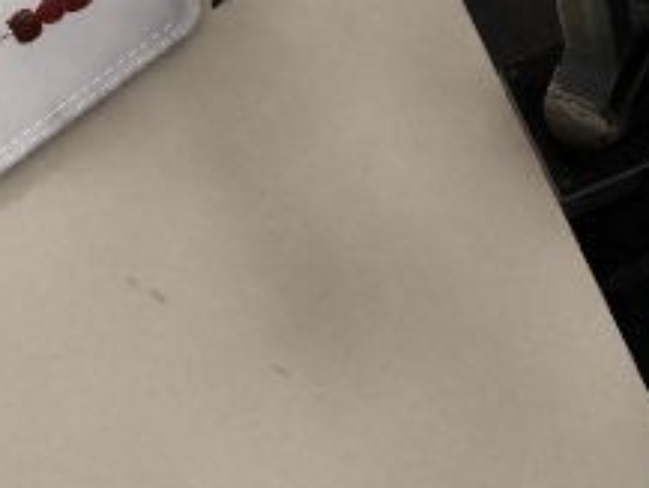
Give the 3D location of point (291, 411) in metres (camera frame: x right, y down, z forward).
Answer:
(-0.027, 0.138, 3.755)

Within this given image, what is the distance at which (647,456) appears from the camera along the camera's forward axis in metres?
3.769

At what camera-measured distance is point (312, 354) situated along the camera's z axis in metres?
3.768

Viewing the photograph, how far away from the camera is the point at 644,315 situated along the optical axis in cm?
457.5

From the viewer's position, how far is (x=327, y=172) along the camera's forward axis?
3808mm

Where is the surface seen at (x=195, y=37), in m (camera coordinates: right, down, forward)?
(-0.109, -0.174, 3.828)

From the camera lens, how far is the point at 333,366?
12.359ft

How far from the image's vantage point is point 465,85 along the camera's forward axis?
3.835m

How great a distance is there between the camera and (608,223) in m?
4.465

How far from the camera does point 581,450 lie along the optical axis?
148.26 inches

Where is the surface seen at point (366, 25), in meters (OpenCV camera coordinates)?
(0.036, -0.185, 3.842)

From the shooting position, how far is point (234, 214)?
12.443ft
